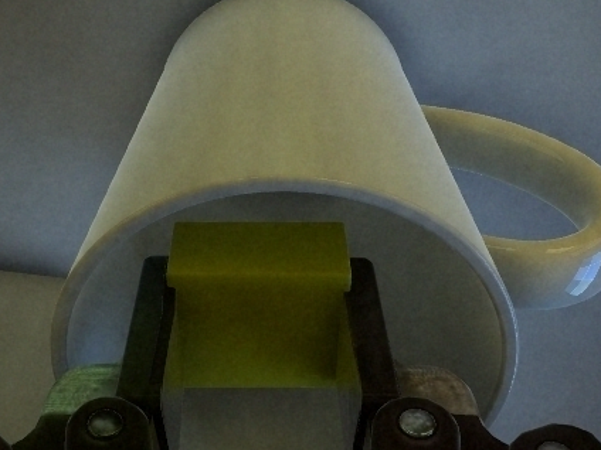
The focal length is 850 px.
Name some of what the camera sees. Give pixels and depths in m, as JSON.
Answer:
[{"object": "yellow block", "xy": [257, 324], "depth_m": 0.152}]

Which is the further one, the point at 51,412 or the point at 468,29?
the point at 468,29

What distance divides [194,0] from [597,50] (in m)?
0.11

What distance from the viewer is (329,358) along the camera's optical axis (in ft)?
0.52

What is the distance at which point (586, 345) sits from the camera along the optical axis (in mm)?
294

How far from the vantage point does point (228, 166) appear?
0.13 m

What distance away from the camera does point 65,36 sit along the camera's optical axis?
0.23 metres

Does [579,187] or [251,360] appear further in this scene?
[579,187]

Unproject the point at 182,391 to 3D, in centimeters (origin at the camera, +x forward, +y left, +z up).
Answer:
(15.2, 2.1, -3.0)

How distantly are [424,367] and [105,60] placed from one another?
0.14 meters

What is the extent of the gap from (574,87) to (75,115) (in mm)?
140

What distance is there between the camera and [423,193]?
13.6 cm

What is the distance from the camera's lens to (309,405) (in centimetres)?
19.2

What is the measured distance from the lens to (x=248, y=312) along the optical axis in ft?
0.49

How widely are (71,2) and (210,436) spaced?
0.12 m

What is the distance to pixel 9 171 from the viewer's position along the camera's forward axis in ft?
0.82

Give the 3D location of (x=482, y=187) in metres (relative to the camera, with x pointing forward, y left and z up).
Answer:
(0.256, -0.054, 0.011)
